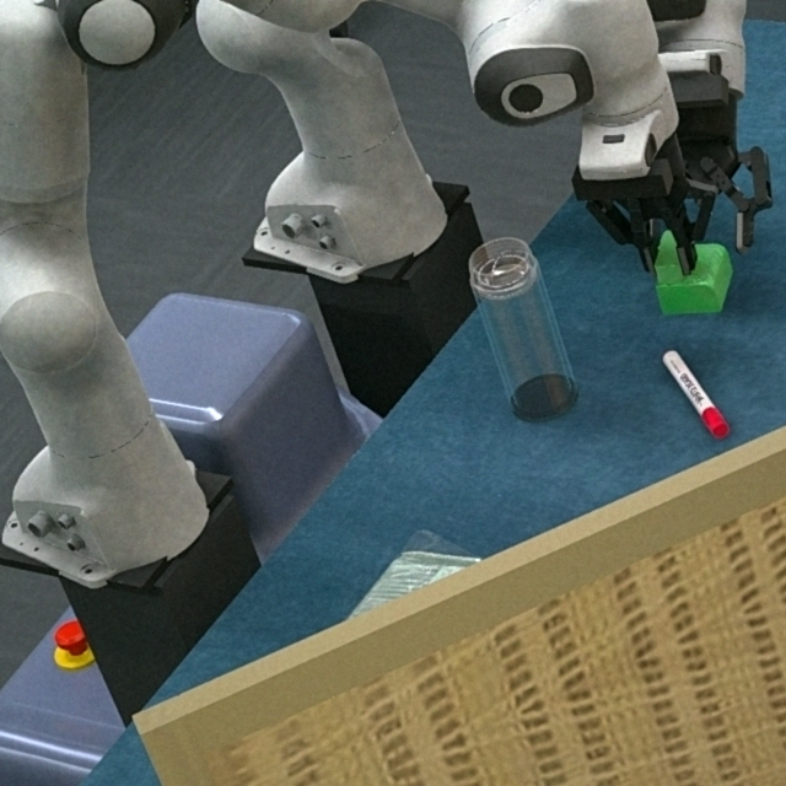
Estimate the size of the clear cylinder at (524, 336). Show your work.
Actual span: about 19.7 cm
Edge pixels: (493, 239), (551, 419)
Span in pixels = sqrt((551 - 493)^2 + (419 - 239)^2) = 189 px
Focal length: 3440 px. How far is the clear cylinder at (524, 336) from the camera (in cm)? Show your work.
Distance from the camera = focal length * actual span / span in pixels = 3440 * 19.7 / 189 = 358.6 cm
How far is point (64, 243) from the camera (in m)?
3.272
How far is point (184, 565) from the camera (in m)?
3.471
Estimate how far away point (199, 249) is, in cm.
525.5
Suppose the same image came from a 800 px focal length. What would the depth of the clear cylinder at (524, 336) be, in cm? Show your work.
Distance from the camera = focal length * actual span / span in pixels = 800 * 19.7 / 189 = 83.4 cm
